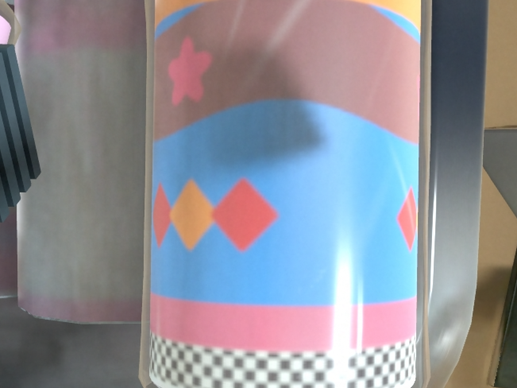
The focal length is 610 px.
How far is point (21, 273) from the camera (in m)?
0.19
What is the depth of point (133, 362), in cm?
20.0
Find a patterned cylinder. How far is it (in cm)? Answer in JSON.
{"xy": [326, 247], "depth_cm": 12.4}
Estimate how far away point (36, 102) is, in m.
0.18
